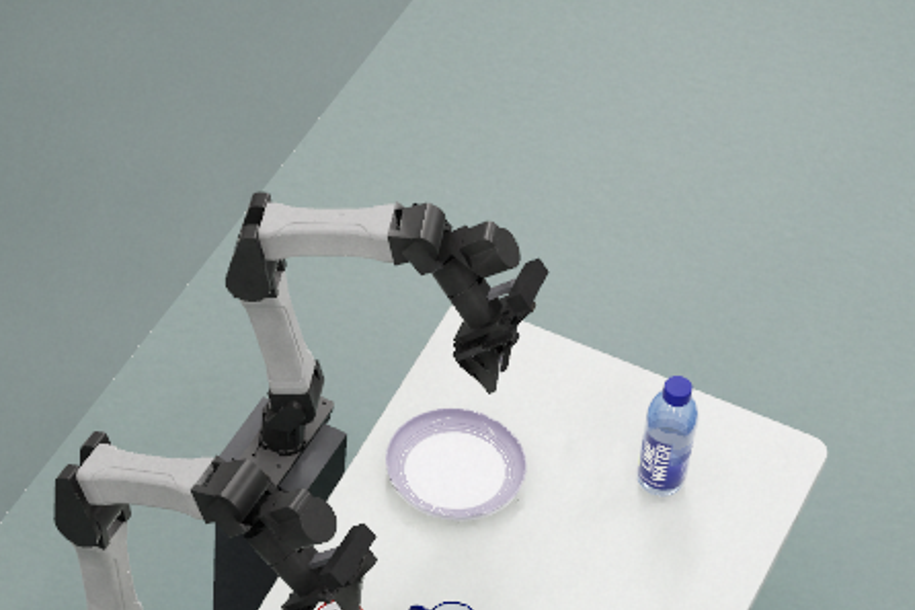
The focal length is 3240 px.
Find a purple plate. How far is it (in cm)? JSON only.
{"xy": [474, 471], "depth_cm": 461.4}
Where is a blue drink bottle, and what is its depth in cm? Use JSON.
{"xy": [671, 422], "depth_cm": 451.4}
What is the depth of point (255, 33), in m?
6.23
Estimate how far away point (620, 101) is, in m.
6.26
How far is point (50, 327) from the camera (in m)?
5.71
